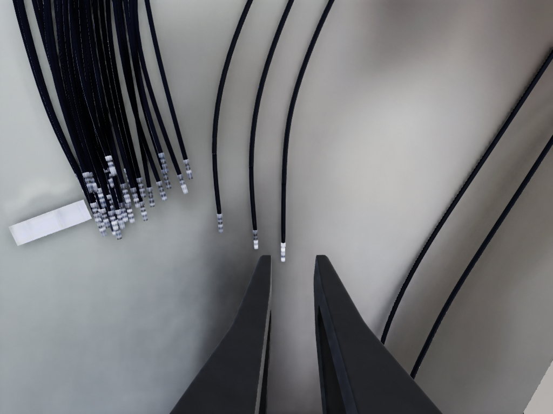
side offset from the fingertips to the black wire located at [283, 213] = 0.003 metres left
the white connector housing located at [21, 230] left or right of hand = left
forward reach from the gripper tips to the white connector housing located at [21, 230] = 0.024 metres
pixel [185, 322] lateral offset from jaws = 0.042 metres left
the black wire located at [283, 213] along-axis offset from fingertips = 0.030 metres
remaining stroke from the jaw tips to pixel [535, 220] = 0.030 metres
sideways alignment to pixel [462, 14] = 0.061 metres right
